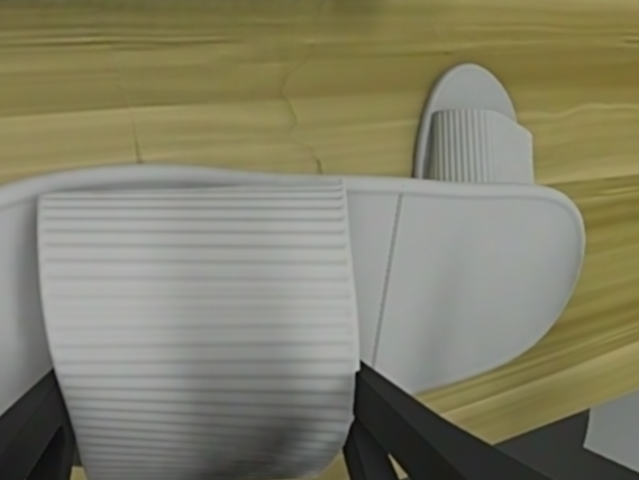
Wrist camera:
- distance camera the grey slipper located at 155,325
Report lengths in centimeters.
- 8.4 cm
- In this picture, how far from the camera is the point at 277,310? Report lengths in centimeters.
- 9.5 cm
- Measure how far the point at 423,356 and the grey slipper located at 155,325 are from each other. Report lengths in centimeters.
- 13.2 cm
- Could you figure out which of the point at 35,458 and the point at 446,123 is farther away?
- the point at 446,123
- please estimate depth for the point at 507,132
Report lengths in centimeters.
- 37.4 cm
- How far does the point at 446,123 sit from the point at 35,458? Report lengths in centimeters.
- 35.2 cm
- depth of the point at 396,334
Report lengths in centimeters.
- 18.1 cm
